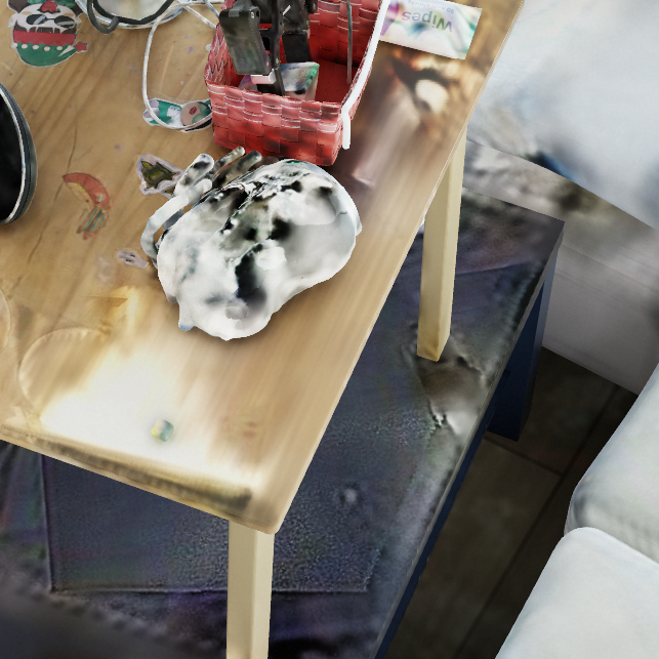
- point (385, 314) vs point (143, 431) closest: point (143, 431)
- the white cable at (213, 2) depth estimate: 1.87 m
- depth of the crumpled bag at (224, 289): 1.65 m
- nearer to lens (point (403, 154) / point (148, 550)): point (403, 154)
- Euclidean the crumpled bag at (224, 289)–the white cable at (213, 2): 0.33 m
